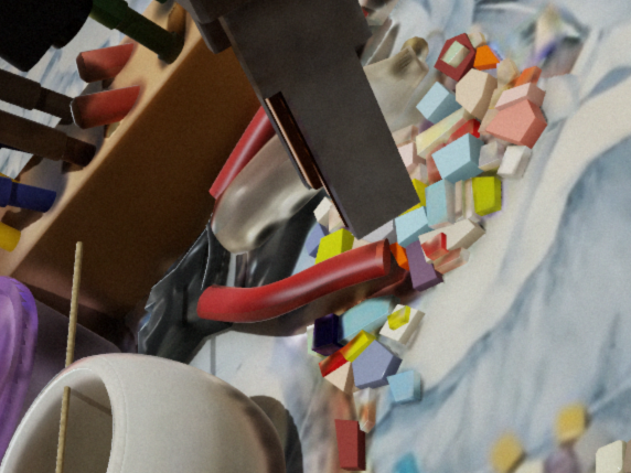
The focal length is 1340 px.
Query: Please tell me the depth of the point at (177, 42) as seen from the camera. Give it in metres. Use a full sentence.
Result: Looking through the camera, the point at (177, 42) is about 0.616m away.
Query: Find the depth of the red handled tile nippers seen at (173, 300). Give it in metres. Use a full sentence.
Result: In camera coordinates, the red handled tile nippers seen at (173, 300) have a depth of 0.630m.
Query: Can you tell how far the loose white tile seen at (509, 167) is from the camera? Give it in metres. Use a full sentence.
Result: Seen from the camera, the loose white tile seen at (509, 167) lies at a depth of 0.498m.
